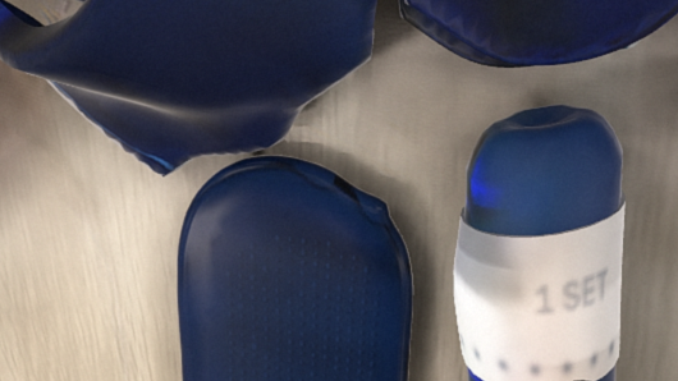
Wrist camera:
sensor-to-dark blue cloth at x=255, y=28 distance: 17.6 centimetres.
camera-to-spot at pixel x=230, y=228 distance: 23.4 centimetres.
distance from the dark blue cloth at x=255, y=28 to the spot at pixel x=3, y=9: 7.2 centimetres.
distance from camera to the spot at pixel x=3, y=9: 18.9 centimetres.
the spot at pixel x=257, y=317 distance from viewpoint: 24.5 centimetres.
